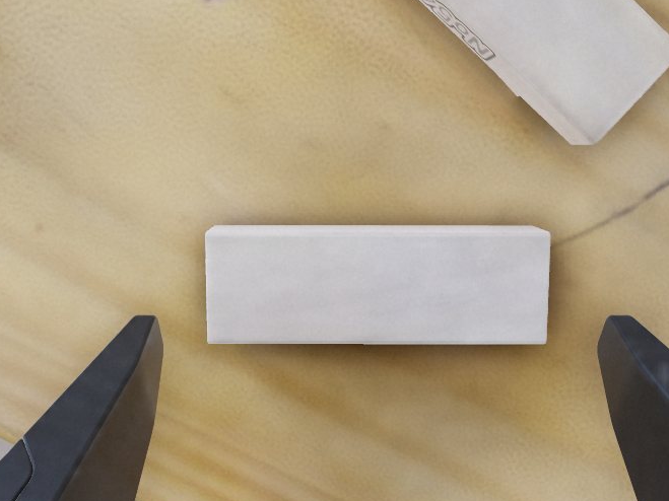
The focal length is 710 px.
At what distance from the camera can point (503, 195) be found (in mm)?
167

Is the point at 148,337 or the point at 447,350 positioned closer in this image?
the point at 148,337

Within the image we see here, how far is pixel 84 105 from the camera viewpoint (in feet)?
0.535

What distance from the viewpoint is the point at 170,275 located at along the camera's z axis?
16.9 centimetres

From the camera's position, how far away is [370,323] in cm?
15.6

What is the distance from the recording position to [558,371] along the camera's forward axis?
173 millimetres

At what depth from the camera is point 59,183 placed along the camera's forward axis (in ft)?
0.543

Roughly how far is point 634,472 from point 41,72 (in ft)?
0.490

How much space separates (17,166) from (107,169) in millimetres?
21

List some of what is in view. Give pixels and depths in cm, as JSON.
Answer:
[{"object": "wooden block", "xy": [420, 279], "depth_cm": 15.5}]

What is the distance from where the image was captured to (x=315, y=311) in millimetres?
156

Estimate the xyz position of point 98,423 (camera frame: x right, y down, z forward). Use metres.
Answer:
(-0.036, 0.026, 0.109)

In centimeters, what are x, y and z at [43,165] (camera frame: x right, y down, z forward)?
(-6.8, -2.0, 16.5)

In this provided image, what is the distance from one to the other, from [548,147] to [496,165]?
1.3cm

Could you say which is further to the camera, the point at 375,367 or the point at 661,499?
the point at 375,367

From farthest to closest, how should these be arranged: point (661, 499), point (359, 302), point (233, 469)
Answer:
point (233, 469) → point (359, 302) → point (661, 499)

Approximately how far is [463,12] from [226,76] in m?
0.058

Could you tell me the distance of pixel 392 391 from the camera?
17.4 centimetres
